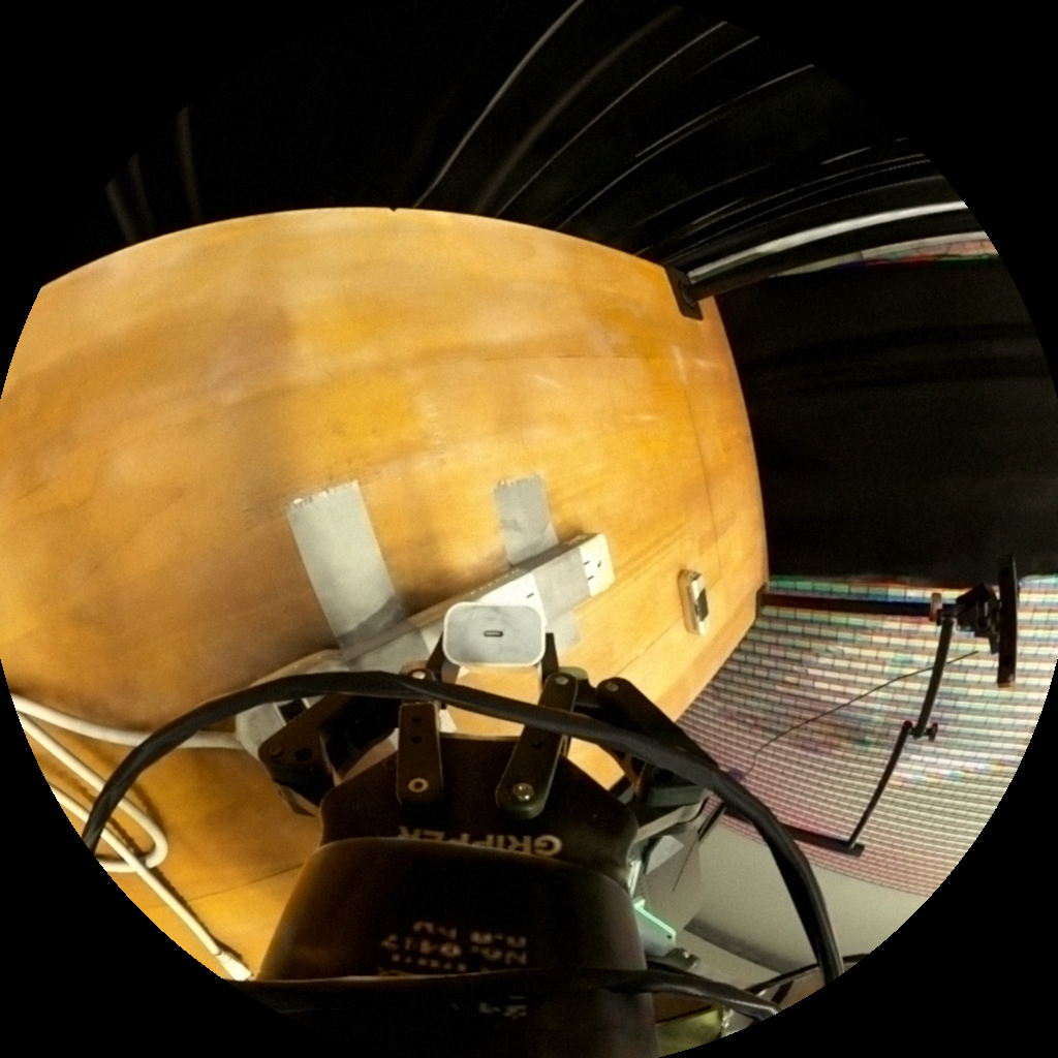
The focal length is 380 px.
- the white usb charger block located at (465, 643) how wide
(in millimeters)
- Approximately 41 millimeters.
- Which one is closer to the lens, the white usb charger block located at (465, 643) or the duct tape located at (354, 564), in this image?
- The white usb charger block.
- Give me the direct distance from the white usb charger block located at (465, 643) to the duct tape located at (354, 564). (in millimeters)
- Approximately 103 millimeters.
